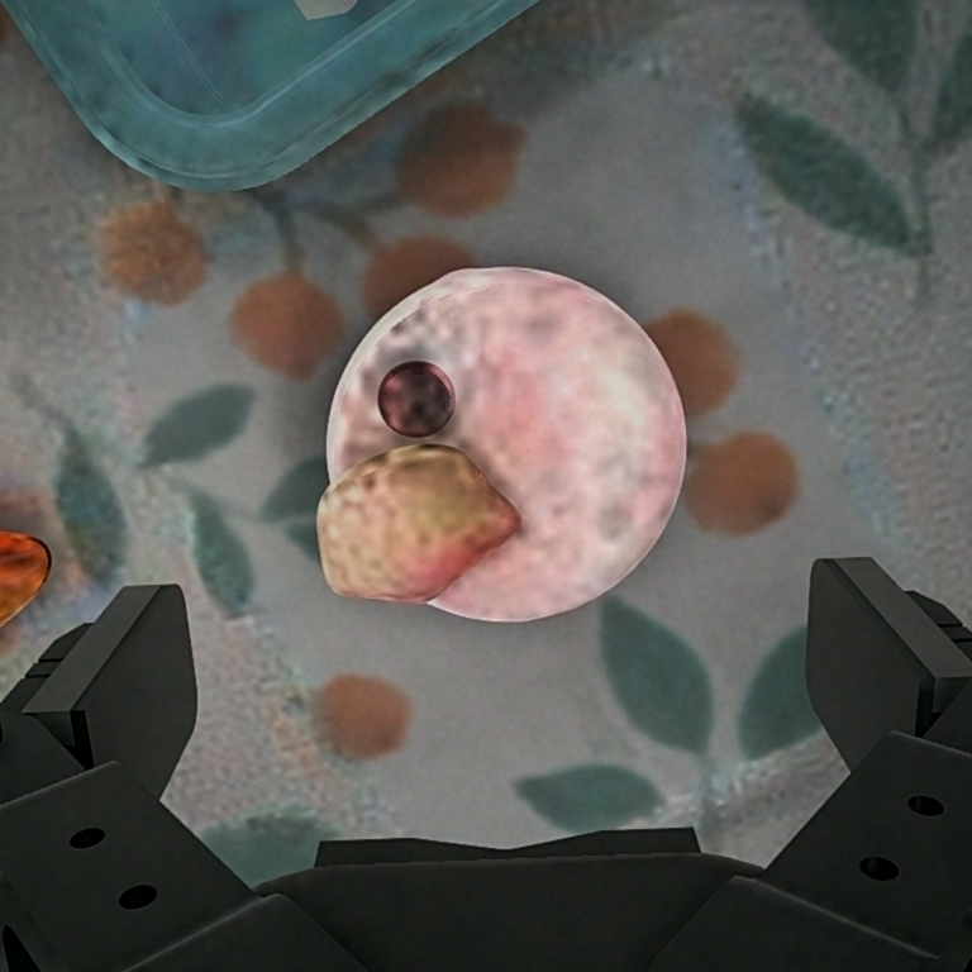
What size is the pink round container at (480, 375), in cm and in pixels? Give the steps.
True span ≈ 6.4 cm
Opposite edges: (330, 415), (683, 473)
Span in the image = √((683 − 330)² + (473 − 415)²) = 358 px
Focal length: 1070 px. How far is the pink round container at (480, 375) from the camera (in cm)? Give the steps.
Distance from the camera = focal length × true span ÷ span in the image = 1070 × 6.4 ÷ 358 = 19.1 cm
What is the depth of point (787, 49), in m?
0.202
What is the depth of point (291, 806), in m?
0.246
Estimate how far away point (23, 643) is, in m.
0.232
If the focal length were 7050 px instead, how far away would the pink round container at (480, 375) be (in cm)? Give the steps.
Distance from the camera = focal length × true span ÷ span in the image = 7050 × 6.4 ÷ 358 = 126.0 cm
